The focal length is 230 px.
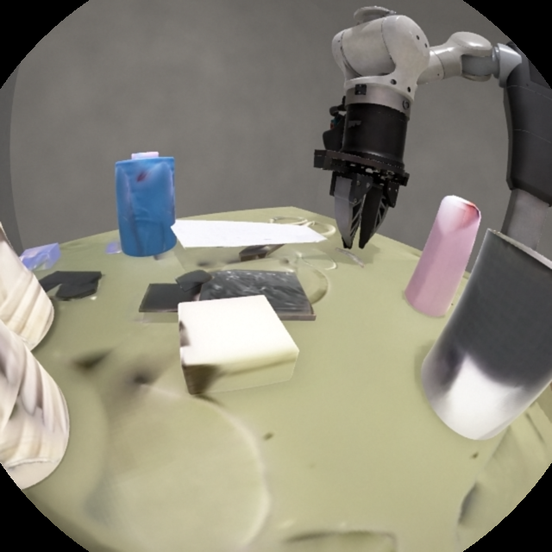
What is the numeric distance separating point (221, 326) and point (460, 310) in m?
0.13

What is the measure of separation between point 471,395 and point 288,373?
0.323 feet

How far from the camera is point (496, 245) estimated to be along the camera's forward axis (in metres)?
0.07

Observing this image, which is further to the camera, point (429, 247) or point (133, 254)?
point (133, 254)

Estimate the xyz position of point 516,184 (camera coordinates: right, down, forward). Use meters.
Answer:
(0.556, -0.213, 0.288)

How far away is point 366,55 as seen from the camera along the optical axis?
0.15 metres

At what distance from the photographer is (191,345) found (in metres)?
0.10

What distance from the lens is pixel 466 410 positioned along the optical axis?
7.5cm

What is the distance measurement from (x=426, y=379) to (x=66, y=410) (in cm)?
19.9

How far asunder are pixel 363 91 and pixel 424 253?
167 millimetres

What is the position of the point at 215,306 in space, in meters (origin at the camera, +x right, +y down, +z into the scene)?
(-0.034, 0.017, 0.124)

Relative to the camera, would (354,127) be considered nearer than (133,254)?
Yes

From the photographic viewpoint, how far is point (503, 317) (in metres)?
0.06

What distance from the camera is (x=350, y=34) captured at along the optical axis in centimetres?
14.2

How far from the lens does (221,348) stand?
9.8 cm

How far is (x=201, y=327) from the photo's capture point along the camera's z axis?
10.8cm
